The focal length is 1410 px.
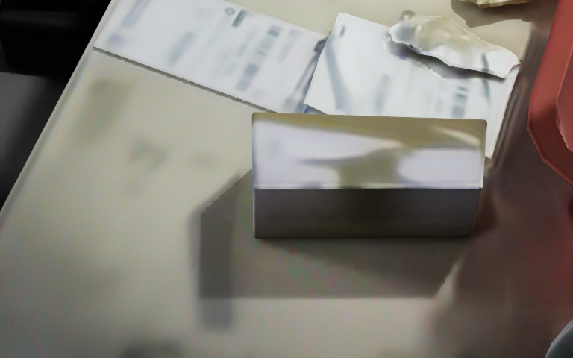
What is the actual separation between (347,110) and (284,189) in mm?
115

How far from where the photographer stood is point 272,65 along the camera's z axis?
0.958m

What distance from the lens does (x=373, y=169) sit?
839 millimetres

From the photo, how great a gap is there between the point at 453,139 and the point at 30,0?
2.781ft

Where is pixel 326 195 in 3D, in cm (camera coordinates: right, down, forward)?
(2.4, 1.0, 83.8)

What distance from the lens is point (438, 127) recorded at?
85.8 centimetres

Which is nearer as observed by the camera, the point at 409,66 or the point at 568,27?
the point at 568,27

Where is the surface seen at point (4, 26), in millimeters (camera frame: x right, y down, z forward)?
(-316, -171, 1585)

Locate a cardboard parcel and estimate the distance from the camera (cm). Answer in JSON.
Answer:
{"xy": [420, 180], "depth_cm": 83.5}

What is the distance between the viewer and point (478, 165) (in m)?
0.841

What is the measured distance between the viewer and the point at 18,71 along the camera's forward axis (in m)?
1.646

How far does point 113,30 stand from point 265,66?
10.9cm

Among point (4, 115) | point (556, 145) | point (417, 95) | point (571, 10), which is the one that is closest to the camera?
point (556, 145)

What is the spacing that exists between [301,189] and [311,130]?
4.3cm

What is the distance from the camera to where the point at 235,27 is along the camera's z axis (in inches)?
38.44

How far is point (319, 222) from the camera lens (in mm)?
864

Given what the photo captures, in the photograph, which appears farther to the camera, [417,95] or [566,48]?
[417,95]

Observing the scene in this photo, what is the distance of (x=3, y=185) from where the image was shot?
1577 millimetres
